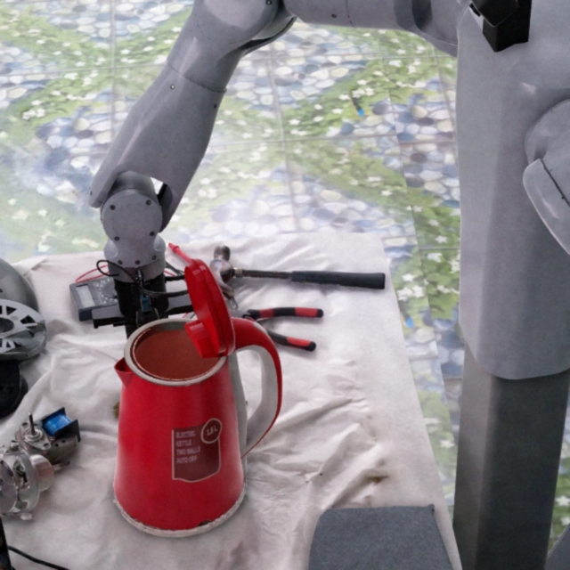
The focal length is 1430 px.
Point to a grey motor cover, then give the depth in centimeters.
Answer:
[31,343], 202.8 centimeters

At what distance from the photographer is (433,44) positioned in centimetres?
165.4

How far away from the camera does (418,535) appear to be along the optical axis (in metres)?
1.75

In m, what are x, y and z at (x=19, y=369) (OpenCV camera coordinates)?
(-0.369, 0.117, 1.991)

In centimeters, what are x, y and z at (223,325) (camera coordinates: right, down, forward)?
(-6.9, 4.6, 162.6)

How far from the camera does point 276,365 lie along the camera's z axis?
176.0 cm

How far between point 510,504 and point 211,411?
0.41 meters

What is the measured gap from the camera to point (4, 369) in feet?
6.52

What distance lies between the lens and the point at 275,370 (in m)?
1.76

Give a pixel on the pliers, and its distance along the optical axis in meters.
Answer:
[305,312], 2.087 meters

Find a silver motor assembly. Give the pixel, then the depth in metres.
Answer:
(18, 482), 1.794 metres

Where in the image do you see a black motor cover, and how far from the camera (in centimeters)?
(10,368), 198.9 centimeters

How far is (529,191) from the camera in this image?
132.3 cm

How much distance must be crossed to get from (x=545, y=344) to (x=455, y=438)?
1.21 m

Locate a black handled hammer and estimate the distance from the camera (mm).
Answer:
(328, 279), 2146 mm

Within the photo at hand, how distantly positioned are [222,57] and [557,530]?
1278 millimetres

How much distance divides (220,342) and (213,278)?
0.07 m

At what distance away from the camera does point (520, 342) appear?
5.286 ft

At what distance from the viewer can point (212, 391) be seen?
5.510 ft

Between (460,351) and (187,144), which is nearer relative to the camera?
(187,144)
